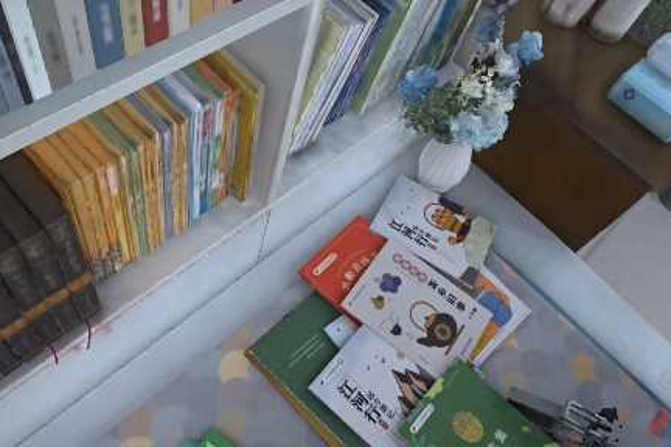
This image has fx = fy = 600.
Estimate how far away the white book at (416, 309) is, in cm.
99.2
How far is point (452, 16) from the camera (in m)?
0.95
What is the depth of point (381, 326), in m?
0.98
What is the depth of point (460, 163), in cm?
110.2
